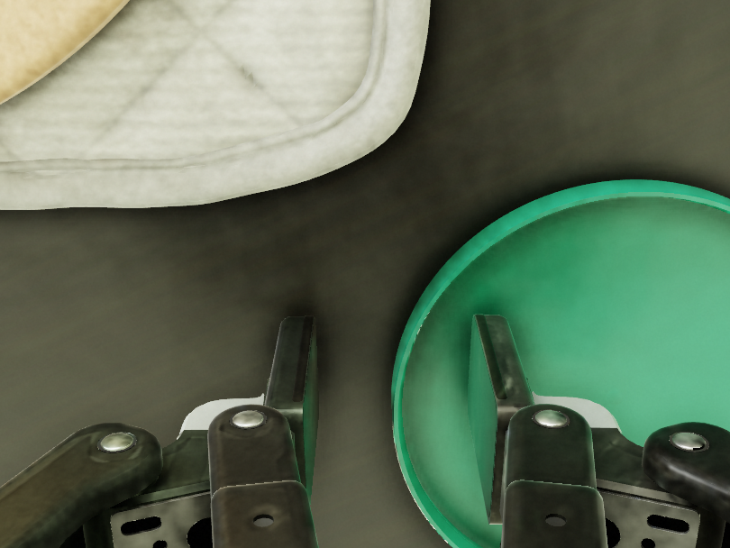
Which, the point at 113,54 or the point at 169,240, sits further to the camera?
the point at 169,240

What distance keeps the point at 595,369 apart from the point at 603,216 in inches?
1.21

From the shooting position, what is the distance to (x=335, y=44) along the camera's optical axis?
15.9 centimetres

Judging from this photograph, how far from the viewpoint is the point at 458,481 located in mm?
204

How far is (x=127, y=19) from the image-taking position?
158mm

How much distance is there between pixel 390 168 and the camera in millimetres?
183

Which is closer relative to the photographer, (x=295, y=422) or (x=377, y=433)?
(x=295, y=422)

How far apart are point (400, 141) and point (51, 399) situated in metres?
0.086

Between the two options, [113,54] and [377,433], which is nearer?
[113,54]

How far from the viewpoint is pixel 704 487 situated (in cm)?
13.3

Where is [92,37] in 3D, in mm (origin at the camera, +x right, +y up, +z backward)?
(-42, 37, -156)

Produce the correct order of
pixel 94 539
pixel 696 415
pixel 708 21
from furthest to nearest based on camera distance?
pixel 696 415 → pixel 708 21 → pixel 94 539

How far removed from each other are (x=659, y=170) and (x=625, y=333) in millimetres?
32

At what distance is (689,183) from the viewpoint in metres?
0.184

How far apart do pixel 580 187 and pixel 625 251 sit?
1.6cm

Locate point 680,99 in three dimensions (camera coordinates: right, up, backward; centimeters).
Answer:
(5.6, 3.1, -17.9)

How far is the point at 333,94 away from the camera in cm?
16.2

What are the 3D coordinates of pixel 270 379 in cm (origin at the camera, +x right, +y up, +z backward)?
(-1.5, -1.7, -16.5)

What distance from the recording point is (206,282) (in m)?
0.191

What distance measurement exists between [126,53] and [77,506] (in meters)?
0.072

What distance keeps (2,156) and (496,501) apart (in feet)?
0.323

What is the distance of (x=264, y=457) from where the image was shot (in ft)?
0.447

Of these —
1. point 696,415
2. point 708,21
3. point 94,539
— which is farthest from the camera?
point 696,415
